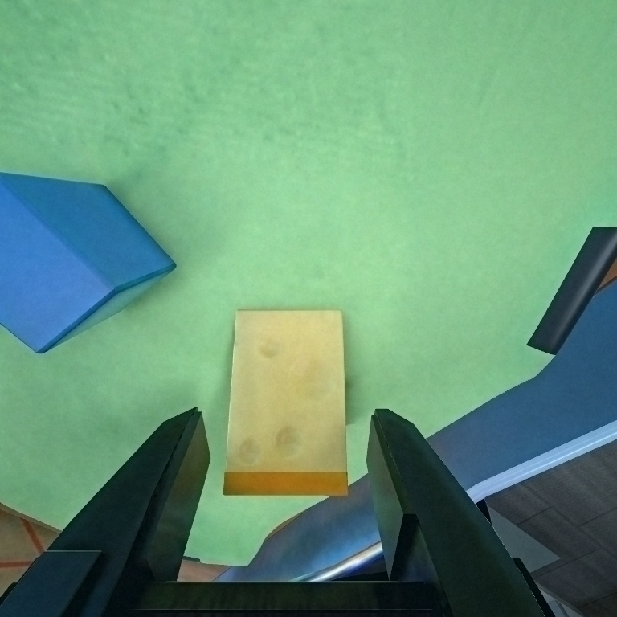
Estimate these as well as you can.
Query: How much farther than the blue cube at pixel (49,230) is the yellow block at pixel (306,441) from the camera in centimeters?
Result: 2.5 cm farther.
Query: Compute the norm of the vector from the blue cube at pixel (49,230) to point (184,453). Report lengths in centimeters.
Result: 5.8 cm or so.
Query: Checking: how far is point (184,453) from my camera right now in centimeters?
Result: The depth is 6.5 cm.
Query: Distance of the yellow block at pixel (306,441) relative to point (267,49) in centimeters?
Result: That's roughly 10.6 cm.
